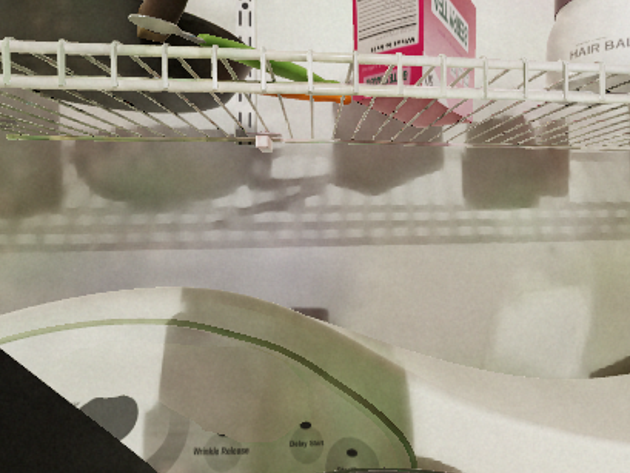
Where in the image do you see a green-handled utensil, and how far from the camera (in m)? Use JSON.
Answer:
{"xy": [210, 40], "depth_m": 0.237}

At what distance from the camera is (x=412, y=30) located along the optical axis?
12.20 inches

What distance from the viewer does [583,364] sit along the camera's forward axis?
22.31 inches

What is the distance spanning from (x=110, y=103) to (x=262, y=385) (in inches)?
11.23

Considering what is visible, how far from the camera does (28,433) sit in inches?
1.84

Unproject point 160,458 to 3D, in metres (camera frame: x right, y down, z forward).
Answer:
(-0.083, 0.124, 0.251)

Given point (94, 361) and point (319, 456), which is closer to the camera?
point (319, 456)

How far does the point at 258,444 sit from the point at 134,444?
0.225 ft

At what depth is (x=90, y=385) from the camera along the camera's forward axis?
0.891 feet

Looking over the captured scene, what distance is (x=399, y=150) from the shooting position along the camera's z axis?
0.552 meters

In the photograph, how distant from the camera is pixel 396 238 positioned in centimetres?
55.9

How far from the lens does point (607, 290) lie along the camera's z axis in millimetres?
559

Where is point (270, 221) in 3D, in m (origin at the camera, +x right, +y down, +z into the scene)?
(-0.054, -0.021, 0.560)

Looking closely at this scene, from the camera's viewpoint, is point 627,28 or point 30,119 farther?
point 30,119

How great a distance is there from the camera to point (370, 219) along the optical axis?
1.832 feet

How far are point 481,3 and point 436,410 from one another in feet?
1.798

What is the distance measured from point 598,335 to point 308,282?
1.432ft

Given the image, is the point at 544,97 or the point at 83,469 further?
the point at 544,97
